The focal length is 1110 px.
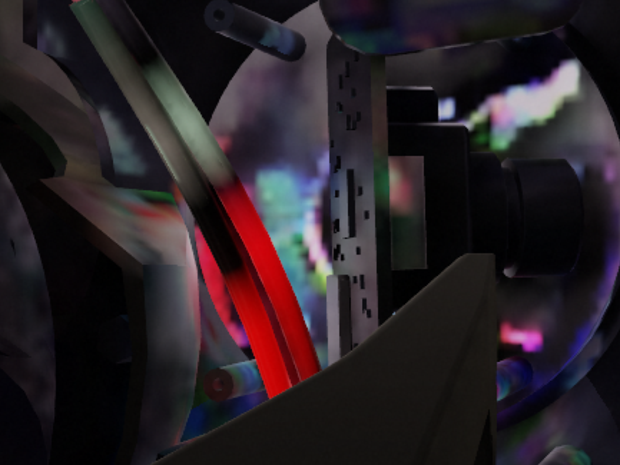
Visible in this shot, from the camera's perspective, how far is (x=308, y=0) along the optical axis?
16.8 centimetres

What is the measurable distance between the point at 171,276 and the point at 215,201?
0.026m

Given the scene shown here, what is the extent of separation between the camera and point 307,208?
0.529ft

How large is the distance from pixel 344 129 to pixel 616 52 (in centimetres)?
4.0

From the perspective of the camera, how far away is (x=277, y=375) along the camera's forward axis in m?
0.130

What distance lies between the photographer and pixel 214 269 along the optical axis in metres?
0.167

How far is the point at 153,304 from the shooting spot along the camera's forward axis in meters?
0.139

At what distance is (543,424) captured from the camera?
0.499 ft

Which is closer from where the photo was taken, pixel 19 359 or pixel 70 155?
pixel 19 359

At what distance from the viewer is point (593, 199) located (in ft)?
0.475

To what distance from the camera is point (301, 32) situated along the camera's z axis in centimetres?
16.2

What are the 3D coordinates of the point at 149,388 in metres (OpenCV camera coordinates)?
(-0.018, 0.019, 0.138)

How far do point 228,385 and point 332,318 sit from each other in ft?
0.051

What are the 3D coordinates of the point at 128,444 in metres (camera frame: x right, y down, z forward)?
(-0.021, 0.025, 0.138)

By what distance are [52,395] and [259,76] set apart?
0.191 ft

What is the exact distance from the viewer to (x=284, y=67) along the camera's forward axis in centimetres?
16.3

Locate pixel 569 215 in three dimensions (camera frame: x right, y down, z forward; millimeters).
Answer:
(31, -2, 132)

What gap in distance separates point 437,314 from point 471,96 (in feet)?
0.268

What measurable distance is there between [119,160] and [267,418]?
0.107 metres
